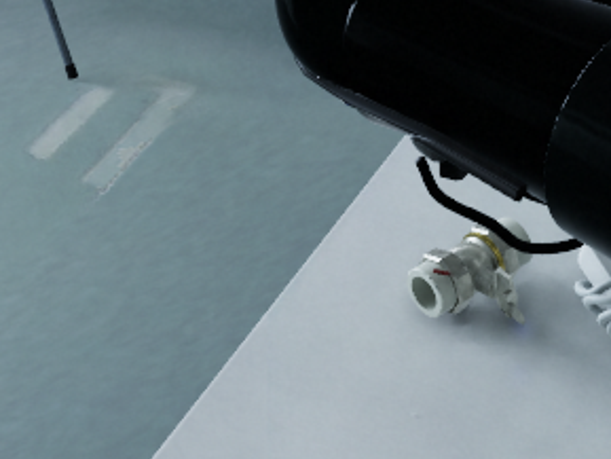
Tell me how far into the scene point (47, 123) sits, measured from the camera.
It's roughly 3.0 m from the lens.

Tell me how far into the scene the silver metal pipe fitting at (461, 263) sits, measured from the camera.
It's roughly 1.5 m from the lens.

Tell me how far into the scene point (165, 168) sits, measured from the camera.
It's roughly 3.0 m from the lens.

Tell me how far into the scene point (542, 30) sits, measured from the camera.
It's roughly 0.8 m from the lens.

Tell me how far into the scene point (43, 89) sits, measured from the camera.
It's roughly 3.1 m from the lens.

